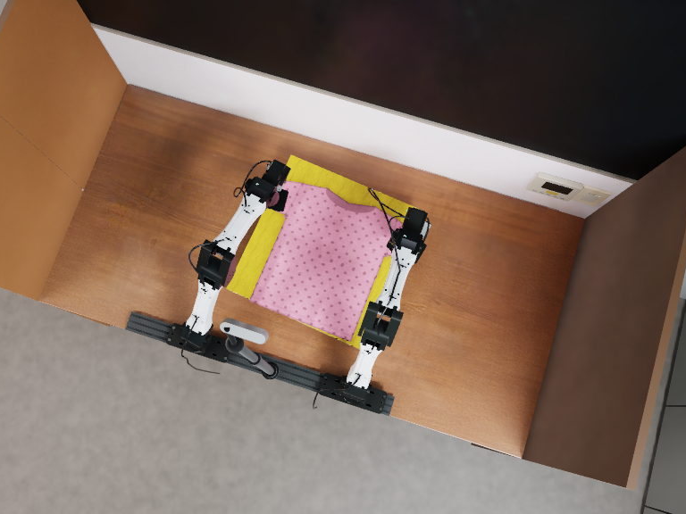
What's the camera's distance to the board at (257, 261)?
roughly 211 cm
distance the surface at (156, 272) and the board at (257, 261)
roughly 34 cm
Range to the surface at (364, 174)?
roughly 227 cm
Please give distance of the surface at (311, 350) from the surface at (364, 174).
roughly 60 cm
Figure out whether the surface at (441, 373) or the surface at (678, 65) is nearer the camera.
the surface at (678, 65)
